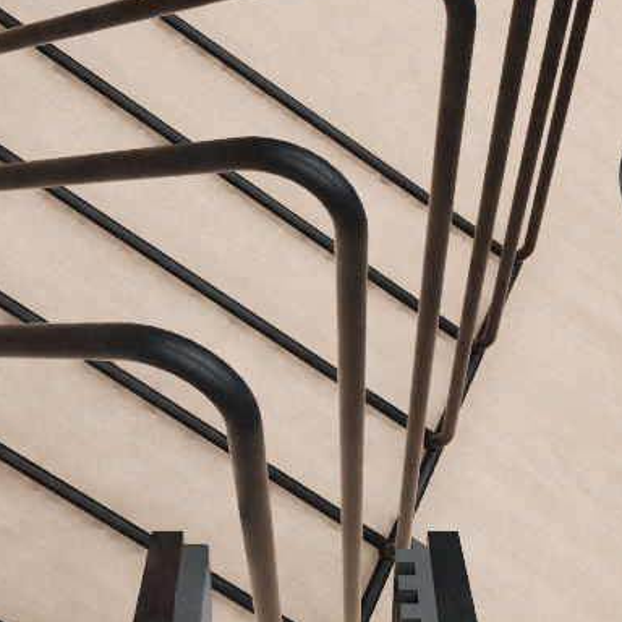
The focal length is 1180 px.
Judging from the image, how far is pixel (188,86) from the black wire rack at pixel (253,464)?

21.9 cm

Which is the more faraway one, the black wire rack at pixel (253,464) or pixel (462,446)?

Pixel (462,446)

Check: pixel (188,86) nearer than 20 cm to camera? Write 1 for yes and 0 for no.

0

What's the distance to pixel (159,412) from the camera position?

29.0 cm

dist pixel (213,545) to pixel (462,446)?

7.6 cm

